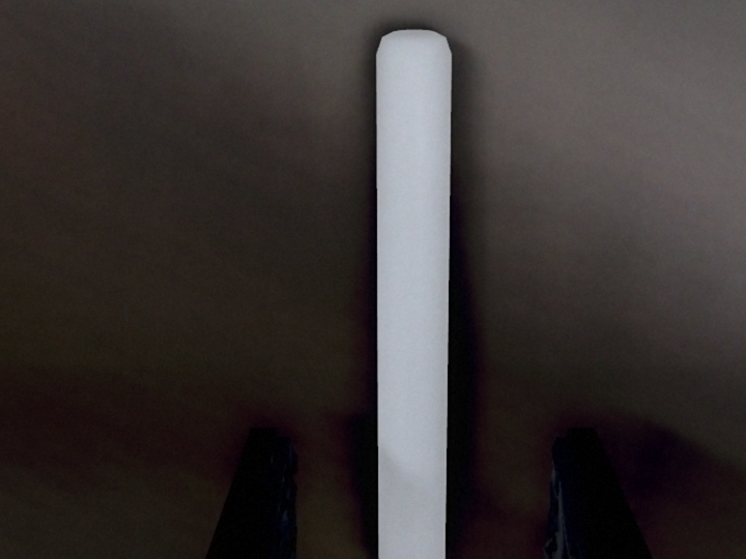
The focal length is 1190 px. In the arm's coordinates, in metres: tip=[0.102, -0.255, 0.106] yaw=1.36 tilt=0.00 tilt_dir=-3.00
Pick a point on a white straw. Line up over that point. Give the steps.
White straw: at (410, 108)
Spot straight below the gripper: (420, 467)
Gap right in the image ~ -0.002 m
Gap up in the image ~ 0.058 m
Image right, in the arm's axes = (cos(yaw), sin(yaw)) = (cos(1.36), sin(1.36)) = (0.209, 0.978)
Image up, in the arm's axes = (-sin(yaw), cos(yaw)) = (-0.978, 0.209)
Move = gap right * image right + gap up * image up = -0.002 * (0.209, 0.978) + 0.058 * (-0.978, 0.209) = (-0.057, 0.010) m
New position = tip + move = (0.102, -0.255) + (-0.057, 0.010) = (0.045, -0.245) m
Length of the move = sqrt((-0.057)**2 + 0.010**2) = 0.058 m
Lined up already (within 0.02 m)? 0.058 >= 0.02, so no
